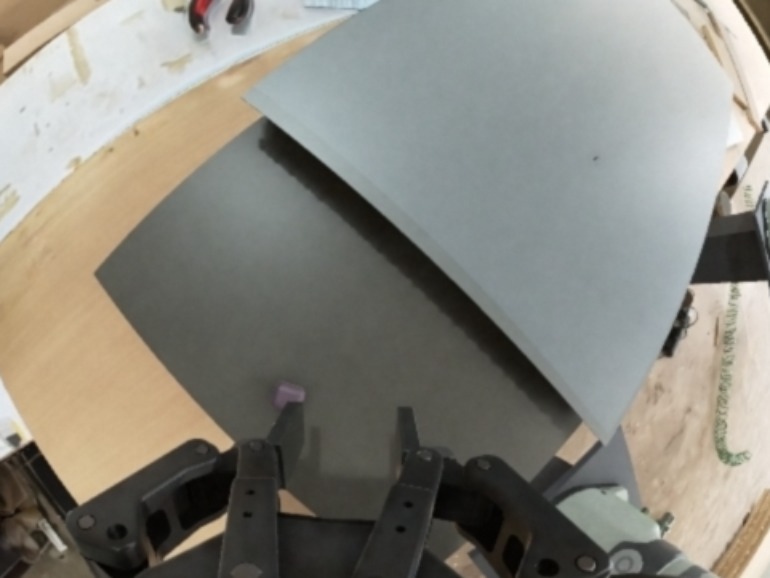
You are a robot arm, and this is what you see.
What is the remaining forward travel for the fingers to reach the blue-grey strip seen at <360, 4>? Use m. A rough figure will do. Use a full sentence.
The approach-axis offset between the TCP and the blue-grey strip seen at <360, 4> is 0.19 m.

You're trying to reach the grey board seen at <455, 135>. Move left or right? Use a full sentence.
With respect to the fingers, the grey board seen at <455, 135> is located on the right.

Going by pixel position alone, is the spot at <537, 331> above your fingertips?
Yes.

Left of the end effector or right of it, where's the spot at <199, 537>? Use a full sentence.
With respect to the fingers, the spot at <199, 537> is located on the left.

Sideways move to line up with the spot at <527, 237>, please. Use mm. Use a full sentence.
The left-right offset of the spot at <527, 237> with respect to the end effector is 100 mm to the right.

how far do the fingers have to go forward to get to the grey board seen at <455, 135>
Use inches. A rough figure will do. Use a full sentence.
The approach depth from the fingertips to the grey board seen at <455, 135> is about 3 in.

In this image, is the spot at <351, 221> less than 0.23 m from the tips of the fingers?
yes

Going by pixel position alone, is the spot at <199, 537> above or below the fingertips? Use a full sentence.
The spot at <199, 537> appears below the fingertips in the image.

